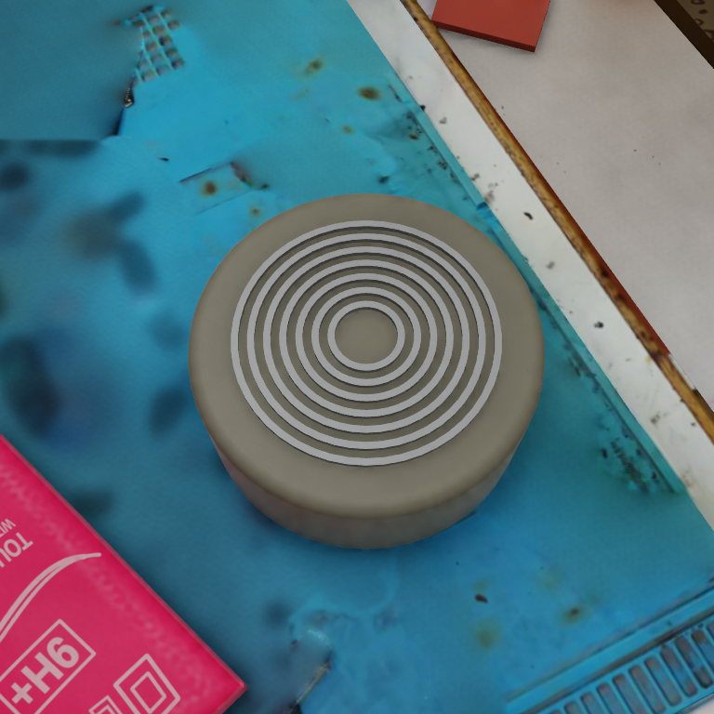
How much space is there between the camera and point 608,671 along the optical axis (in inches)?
11.92

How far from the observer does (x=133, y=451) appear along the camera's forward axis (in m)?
0.337

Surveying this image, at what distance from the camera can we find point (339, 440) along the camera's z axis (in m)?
0.278

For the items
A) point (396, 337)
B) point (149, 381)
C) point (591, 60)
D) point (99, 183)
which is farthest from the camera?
point (591, 60)

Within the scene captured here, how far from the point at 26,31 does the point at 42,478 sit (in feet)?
0.776

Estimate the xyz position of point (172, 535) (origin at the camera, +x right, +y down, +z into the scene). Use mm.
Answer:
(-69, 67, 323)

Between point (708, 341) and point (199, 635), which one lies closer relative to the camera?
point (199, 635)

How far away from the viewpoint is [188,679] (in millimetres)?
290

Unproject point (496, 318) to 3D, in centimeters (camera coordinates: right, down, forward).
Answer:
(4.8, -1.3, 29.6)

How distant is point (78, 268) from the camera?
371 mm

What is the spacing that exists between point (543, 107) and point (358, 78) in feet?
0.388

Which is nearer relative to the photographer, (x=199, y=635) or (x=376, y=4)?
(x=199, y=635)

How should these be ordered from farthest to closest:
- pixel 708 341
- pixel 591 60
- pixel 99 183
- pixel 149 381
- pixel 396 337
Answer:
pixel 591 60 → pixel 708 341 → pixel 99 183 → pixel 149 381 → pixel 396 337

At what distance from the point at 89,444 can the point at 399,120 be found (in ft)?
0.663

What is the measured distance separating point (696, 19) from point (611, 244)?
1.254 meters

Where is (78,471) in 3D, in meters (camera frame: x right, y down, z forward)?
(-0.108, 0.044, 0.334)

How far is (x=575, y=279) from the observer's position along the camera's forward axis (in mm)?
370

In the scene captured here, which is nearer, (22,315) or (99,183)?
(22,315)

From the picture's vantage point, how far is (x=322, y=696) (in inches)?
11.81

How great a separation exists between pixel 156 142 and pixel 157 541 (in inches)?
7.30

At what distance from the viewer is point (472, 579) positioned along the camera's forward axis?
0.316 meters

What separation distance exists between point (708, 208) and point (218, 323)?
0.281 meters

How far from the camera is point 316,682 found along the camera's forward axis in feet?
0.990
